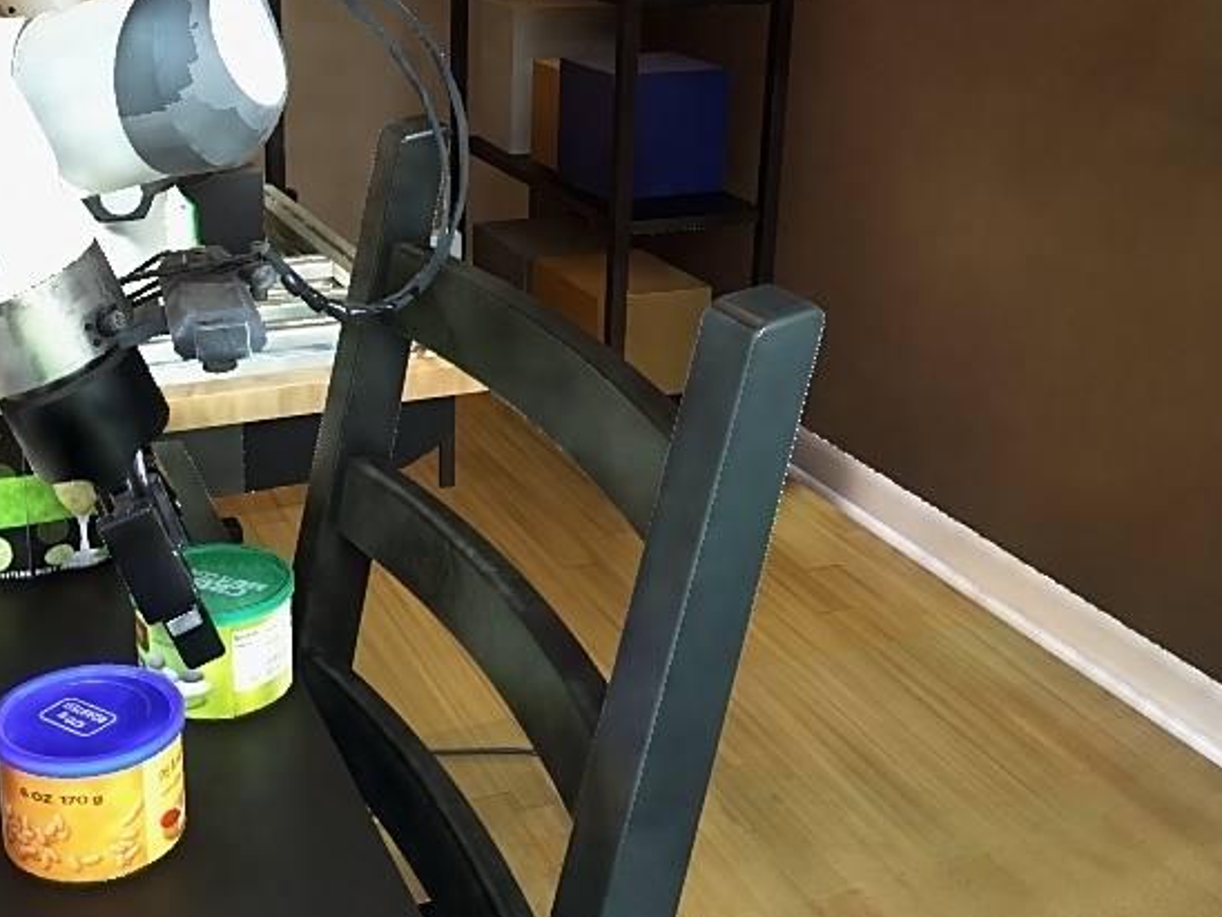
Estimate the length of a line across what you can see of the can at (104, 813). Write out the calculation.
Physical size: about 8.1 cm
Endpoints: (2, 826), (184, 804)
Apparent size = sqrt((184 - 2)^2 + (826 - 804)^2) = 183 px
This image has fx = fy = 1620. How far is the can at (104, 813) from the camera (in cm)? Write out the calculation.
Depth = focal length * physical size / apparent size = 1620 * 8.1 / 183 = 71.7 cm
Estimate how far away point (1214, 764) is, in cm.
217.4
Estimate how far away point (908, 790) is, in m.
2.10
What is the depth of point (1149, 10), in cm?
217.0
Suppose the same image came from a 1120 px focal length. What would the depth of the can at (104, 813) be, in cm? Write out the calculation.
Depth = focal length * physical size / apparent size = 1120 * 8.1 / 183 = 49.6 cm
